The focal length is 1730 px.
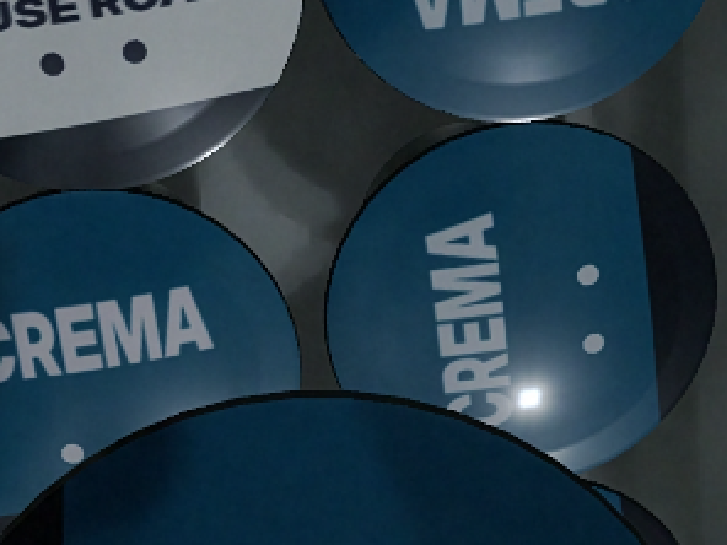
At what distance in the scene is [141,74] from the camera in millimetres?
153

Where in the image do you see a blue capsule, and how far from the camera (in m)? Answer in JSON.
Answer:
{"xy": [571, 344], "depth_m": 0.171}

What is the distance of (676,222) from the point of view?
16.9 cm

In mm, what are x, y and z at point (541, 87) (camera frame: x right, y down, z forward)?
(17, -17, 162)

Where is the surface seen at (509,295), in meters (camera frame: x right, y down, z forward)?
(0.014, 0.002, 0.168)

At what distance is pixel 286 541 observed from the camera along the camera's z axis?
7.9cm

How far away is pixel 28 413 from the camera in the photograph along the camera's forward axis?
0.163 m

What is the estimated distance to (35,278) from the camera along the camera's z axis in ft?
0.521

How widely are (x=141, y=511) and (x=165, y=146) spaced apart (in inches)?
3.20

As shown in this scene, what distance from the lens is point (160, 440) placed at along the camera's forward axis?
0.079m

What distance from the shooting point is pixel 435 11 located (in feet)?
0.518

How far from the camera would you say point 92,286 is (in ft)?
0.523
